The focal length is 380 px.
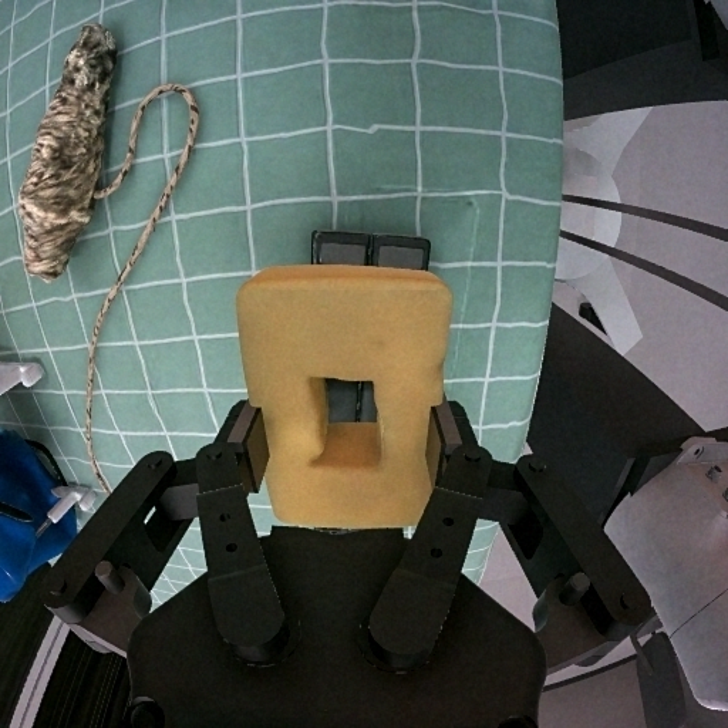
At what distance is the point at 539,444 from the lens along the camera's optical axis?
484 mm

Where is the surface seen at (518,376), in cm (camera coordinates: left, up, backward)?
(-10.3, -0.8, -23.8)

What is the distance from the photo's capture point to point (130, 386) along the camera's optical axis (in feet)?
0.777

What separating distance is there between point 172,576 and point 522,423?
1.337ft

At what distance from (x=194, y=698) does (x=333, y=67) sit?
0.784 ft

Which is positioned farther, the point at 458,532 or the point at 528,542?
the point at 528,542

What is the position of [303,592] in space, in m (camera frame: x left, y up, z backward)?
(0.012, -0.046, -0.065)

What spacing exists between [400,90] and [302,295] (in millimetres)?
136

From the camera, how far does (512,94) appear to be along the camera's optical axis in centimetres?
15.7

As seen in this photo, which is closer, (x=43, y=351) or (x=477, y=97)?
(x=477, y=97)

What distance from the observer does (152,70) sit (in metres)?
0.144

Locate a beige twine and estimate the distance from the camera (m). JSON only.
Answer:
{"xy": [175, 174], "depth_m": 0.171}

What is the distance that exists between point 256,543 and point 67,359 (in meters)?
0.261

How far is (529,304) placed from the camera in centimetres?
21.5

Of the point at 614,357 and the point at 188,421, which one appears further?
the point at 614,357

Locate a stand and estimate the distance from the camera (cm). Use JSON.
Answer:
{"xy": [54, 512], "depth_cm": 25.7}

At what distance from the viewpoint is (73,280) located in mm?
200

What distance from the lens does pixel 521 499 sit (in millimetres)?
96

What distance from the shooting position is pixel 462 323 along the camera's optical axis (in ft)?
0.723

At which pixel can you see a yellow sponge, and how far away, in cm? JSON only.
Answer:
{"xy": [366, 461], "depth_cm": 14.4}
